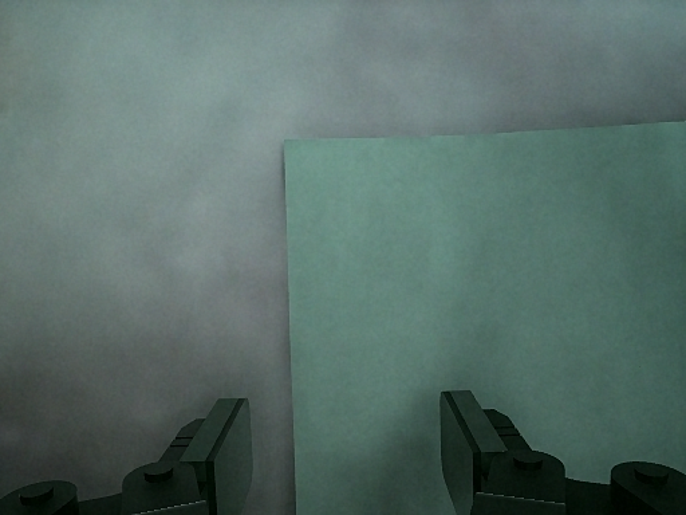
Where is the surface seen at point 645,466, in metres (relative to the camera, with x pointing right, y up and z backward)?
(0.049, -0.034, -0.101)

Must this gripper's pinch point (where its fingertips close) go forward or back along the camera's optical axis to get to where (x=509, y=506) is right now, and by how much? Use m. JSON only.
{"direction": "back", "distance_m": 0.064}

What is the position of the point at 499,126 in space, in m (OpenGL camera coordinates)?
(0.043, 0.036, -0.169)

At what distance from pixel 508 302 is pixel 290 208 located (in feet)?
0.21

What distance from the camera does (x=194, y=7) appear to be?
172 millimetres

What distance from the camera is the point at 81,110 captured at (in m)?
0.17

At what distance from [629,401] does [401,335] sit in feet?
0.20

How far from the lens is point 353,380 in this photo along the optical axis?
162mm

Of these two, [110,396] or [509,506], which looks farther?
[110,396]

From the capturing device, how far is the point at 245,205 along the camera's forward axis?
0.17 meters

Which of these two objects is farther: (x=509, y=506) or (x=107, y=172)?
(x=107, y=172)

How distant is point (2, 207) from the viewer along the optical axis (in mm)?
168

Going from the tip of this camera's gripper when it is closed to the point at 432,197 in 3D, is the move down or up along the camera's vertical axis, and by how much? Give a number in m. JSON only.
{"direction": "up", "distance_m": 0.059}

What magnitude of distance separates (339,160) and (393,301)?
0.133ft

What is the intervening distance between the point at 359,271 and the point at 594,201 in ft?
0.21

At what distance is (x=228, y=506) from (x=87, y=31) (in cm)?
13.2

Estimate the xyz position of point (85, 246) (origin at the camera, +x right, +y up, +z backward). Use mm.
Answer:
(-70, 3, -167)

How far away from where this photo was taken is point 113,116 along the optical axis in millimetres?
170

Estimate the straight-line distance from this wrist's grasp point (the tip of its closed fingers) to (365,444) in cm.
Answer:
1.5

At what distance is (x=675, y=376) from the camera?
159mm

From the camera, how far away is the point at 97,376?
0.539ft

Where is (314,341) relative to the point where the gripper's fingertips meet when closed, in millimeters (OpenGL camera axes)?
(-8, 22, -15)

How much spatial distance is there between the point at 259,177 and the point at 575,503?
0.360ft

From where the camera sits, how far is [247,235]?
6.58 inches

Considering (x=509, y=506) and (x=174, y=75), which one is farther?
(x=174, y=75)
